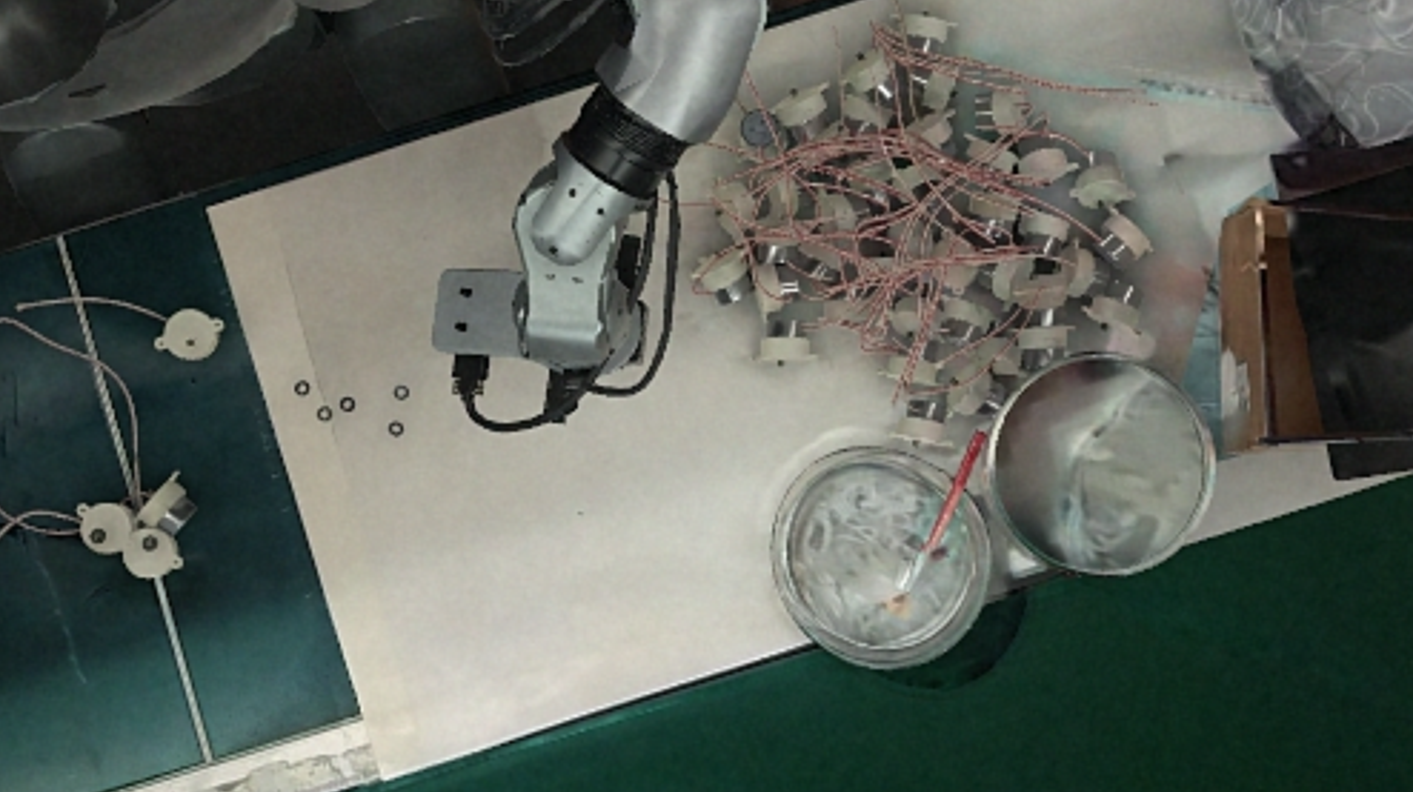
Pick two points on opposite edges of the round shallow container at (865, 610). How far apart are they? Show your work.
True size ≈ 14.1 cm
Opposite edges: (778, 507), (980, 608)
Apparent size = √((980 - 778)² + (608 - 507)²) = 226 px
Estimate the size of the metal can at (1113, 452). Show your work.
True size ≈ 13.6 cm
Opposite edges: (1018, 548), (1181, 386)
Apparent size = √((1181 - 1018)² + (548 - 386)²) = 230 px
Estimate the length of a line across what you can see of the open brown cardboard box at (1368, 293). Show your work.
True size ≈ 14.1 cm
Opposite edges: (1368, 209), (1368, 439)
Apparent size = 439 - 209 = 230 px
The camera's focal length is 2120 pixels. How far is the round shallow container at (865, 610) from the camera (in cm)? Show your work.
Depth = focal length × true size / apparent size = 2120 × 14.1 / 226 = 132.3 cm
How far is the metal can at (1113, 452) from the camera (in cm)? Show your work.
Depth = focal length × true size / apparent size = 2120 × 13.6 / 230 = 125.4 cm
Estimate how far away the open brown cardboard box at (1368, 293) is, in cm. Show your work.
Depth = focal length × true size / apparent size = 2120 × 14.1 / 230 = 130.0 cm
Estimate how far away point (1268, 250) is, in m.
1.351
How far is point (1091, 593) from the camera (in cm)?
134.0
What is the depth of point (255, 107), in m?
2.096
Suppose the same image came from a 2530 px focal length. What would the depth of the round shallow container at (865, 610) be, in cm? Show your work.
Depth = focal length × true size / apparent size = 2530 × 14.1 / 226 = 157.8 cm
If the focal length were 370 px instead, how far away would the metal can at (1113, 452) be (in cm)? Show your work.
Depth = focal length × true size / apparent size = 370 × 13.6 / 230 = 21.9 cm
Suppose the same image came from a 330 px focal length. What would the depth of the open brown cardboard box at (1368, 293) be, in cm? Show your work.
Depth = focal length × true size / apparent size = 330 × 14.1 / 230 = 20.2 cm
